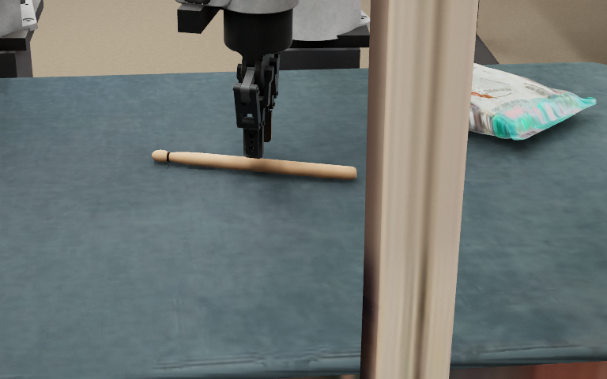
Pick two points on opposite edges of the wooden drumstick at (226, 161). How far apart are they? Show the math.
Real size ~ 23.9 cm
Edges: (151, 155), (356, 173)
Size in pixels = sqrt((356 - 151)**2 + (173 - 155)**2) = 206 px
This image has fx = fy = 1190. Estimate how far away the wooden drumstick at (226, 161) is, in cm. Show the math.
Distance = focal length * real size / size in pixels = 1190 * 23.9 / 206 = 138.1 cm
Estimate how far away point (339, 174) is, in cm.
134.6
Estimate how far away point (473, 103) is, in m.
1.458
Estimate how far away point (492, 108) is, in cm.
144.8
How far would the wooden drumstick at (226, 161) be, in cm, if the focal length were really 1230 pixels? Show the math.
Distance = focal length * real size / size in pixels = 1230 * 23.9 / 206 = 142.7 cm
